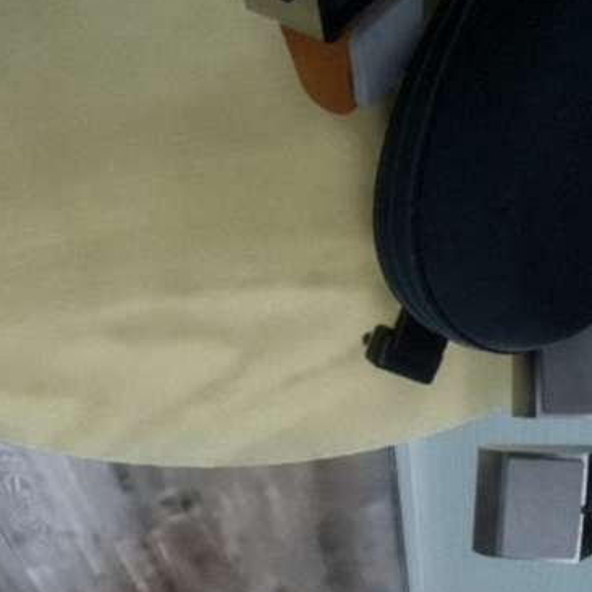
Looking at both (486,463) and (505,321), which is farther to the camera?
(486,463)

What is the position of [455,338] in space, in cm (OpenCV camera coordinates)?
(3.7, 1.0, 12.1)

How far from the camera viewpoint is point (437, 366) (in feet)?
0.46

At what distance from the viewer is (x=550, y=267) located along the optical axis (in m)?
0.10

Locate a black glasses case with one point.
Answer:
[523,157]

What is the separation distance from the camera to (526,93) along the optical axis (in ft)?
0.30

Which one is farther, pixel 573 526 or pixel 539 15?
pixel 573 526

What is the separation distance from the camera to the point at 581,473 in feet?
0.37

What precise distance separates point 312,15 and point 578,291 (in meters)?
0.08

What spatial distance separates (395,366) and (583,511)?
62 millimetres

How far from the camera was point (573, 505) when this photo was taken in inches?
4.42

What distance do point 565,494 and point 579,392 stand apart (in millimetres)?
30

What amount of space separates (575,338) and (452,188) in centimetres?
6.5

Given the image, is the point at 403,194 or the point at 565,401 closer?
the point at 403,194

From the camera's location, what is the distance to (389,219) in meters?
0.11

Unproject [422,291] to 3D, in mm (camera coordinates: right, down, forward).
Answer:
(27, -1, 112)

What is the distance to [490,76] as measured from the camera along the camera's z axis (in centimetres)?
9.4

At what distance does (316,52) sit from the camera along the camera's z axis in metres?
0.11
